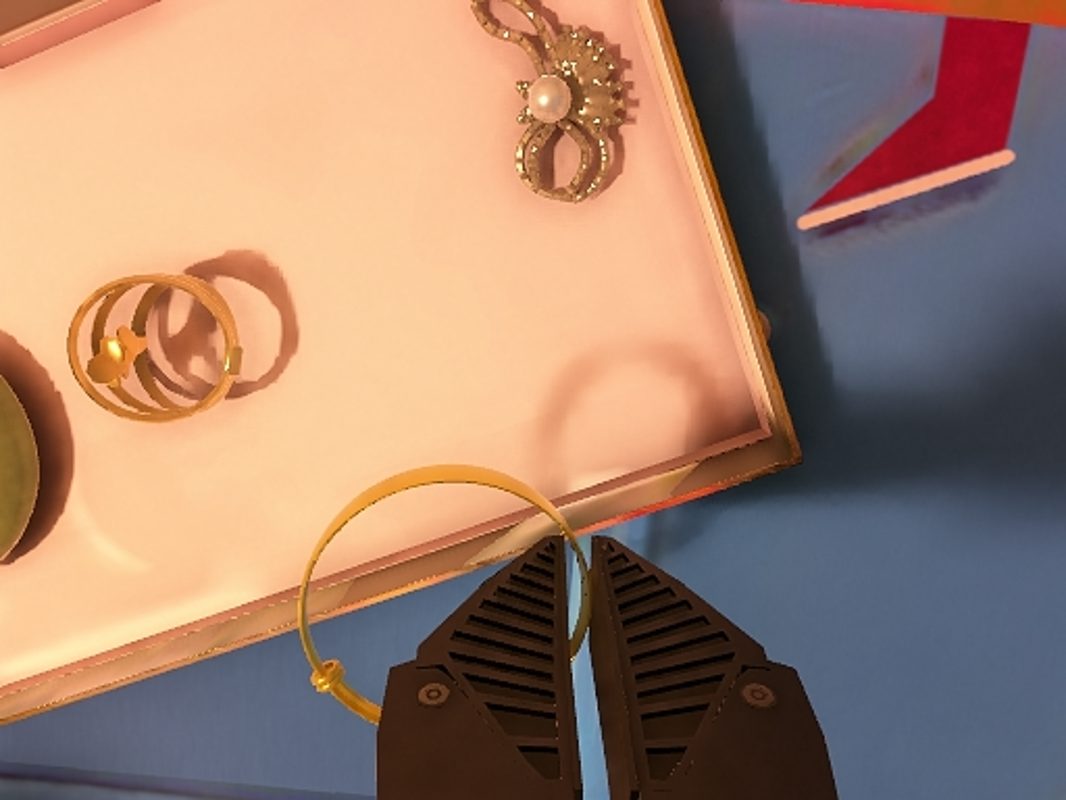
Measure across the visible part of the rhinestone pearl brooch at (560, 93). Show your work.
Real size ≈ 4.7 cm
Opposite edges: (538, 15), (590, 195)
Apparent size = √((590 − 538)² + (195 − 15)²) = 187 px
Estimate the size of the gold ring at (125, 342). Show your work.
Real size ≈ 3.9 cm
Opposite edges: (155, 273), (155, 422)
Apparent size = 422 − 273 = 149 px
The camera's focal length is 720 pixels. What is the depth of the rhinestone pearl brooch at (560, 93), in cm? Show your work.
Distance = focal length × real size / apparent size = 720 × 4.7 / 187 = 18.1 cm
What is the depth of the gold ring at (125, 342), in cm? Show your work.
Distance = focal length × real size / apparent size = 720 × 3.9 / 149 = 18.8 cm
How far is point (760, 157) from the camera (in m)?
0.198
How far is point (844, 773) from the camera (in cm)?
22.8
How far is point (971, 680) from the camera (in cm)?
22.1
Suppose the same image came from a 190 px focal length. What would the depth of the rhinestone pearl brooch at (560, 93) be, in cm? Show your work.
Distance = focal length × real size / apparent size = 190 × 4.7 / 187 = 4.8 cm
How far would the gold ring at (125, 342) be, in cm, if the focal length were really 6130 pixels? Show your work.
Distance = focal length × real size / apparent size = 6130 × 3.9 / 149 = 160.4 cm
